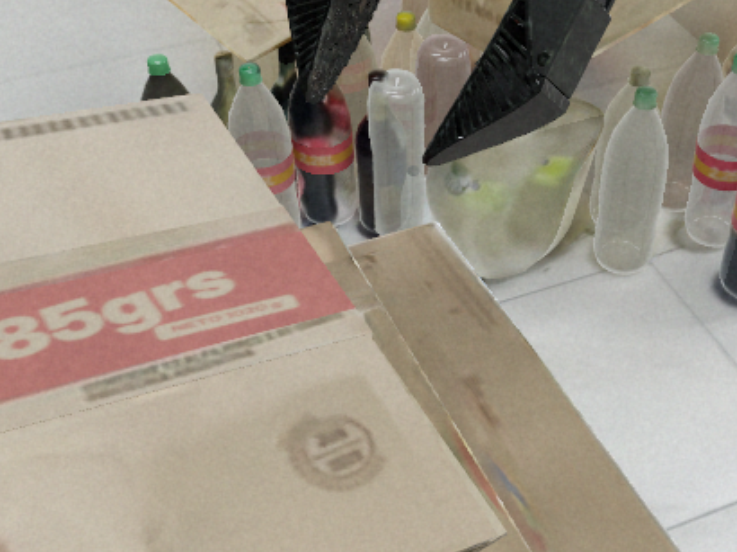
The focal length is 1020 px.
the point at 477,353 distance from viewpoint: 0.7m
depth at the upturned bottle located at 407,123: 1.7m
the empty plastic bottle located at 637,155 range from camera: 1.6m
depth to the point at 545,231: 1.7m
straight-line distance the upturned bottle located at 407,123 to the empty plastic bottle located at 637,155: 0.4m
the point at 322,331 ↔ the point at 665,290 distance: 1.5m
